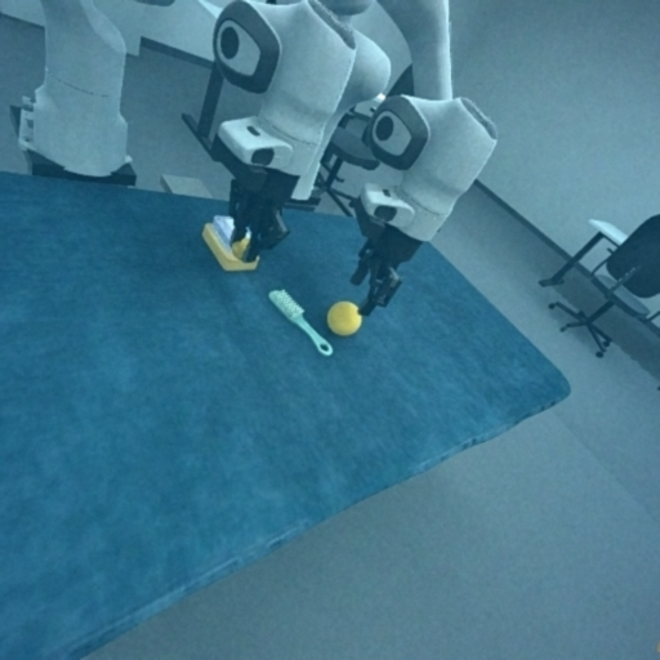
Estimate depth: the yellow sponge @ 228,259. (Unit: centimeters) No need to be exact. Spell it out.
seventy-three centimetres
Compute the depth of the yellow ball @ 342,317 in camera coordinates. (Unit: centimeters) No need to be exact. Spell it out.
seventy-three centimetres
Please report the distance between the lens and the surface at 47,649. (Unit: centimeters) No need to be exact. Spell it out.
thirty-two centimetres
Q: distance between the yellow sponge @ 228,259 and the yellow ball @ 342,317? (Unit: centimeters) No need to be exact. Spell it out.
twenty-three centimetres
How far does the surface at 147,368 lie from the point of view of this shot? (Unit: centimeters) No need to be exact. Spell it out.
fifty-three centimetres
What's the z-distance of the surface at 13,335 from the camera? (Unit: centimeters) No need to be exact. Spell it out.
forty-eight centimetres
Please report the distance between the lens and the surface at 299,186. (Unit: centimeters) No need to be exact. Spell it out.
one hundred five centimetres
